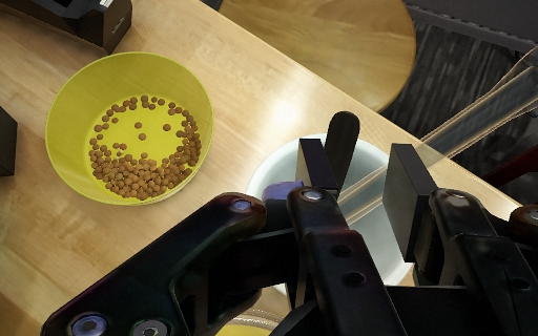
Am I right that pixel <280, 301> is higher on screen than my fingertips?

No.

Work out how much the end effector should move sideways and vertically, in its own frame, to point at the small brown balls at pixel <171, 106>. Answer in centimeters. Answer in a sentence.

The in-plane displacement from the gripper axis to the small brown balls at pixel <171, 106> amounts to 10.5 centimetres left and 5.8 centimetres down.

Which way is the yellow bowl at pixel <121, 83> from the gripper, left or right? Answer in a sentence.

With respect to the fingers, the yellow bowl at pixel <121, 83> is located on the left.

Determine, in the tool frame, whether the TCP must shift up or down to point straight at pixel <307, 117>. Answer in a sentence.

For pointing at pixel <307, 117>, the required vertical shift in the gripper's own frame is down.

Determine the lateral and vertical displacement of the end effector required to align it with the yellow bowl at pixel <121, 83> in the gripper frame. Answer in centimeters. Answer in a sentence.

In the end effector's frame, pointing the fingers straight at the yellow bowl at pixel <121, 83> calls for a shift of 14.4 centimetres left and 3.8 centimetres down.

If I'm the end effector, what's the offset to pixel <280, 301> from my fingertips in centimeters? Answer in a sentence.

Along the gripper's own axes, pixel <280, 301> is offset from the fingertips by 1.8 centimetres left, 17.3 centimetres down and 14.1 centimetres forward.

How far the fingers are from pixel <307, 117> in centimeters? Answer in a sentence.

From the fingertips, the distance to pixel <307, 117> comes to 25.6 centimetres.

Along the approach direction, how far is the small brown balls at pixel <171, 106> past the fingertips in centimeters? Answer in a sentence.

Along where the gripper points, the separation between its tips and the small brown balls at pixel <171, 106> is 24.5 centimetres.

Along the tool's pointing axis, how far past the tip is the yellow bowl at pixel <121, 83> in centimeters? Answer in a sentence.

The fingertips would draw level with the yellow bowl at pixel <121, 83> after a forward move of 24.3 centimetres.

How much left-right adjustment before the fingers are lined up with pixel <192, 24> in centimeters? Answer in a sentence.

To line the gripper up with pixel <192, 24>, it needs to move 9.3 centimetres left.

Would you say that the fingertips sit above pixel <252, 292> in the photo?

Yes.

